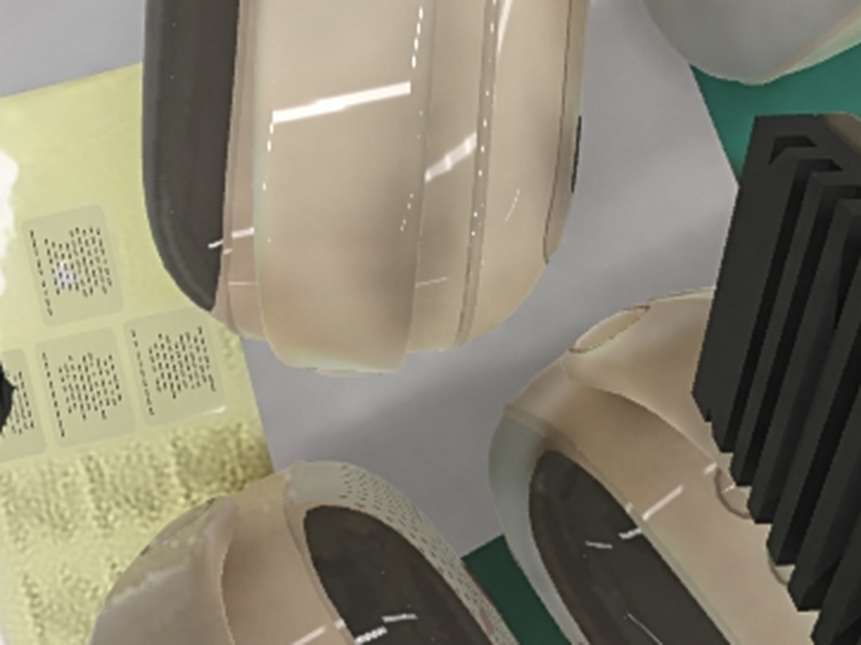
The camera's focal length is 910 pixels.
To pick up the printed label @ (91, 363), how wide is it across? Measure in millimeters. approx. 20 millimeters
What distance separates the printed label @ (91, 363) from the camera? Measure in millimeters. approx. 222 millimeters
